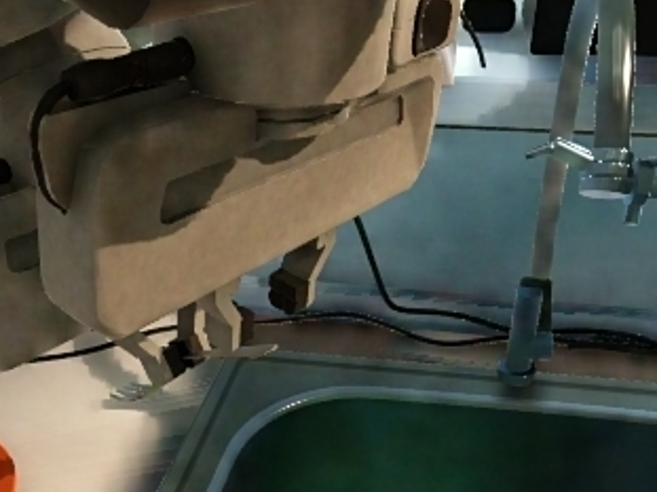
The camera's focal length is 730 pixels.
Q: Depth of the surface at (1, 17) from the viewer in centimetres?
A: The estimated depth of the surface at (1, 17) from the camera is 28.8 cm.
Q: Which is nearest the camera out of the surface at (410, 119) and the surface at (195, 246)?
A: Of the surface at (410, 119) and the surface at (195, 246), nearest the camera position is the surface at (195, 246).
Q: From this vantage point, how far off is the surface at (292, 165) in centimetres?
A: The surface at (292, 165) sits 30.2 cm from the camera.
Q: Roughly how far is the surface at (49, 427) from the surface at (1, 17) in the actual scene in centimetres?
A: In the real scene, the surface at (49, 427) and the surface at (1, 17) are separated by 41.7 cm, point to point.
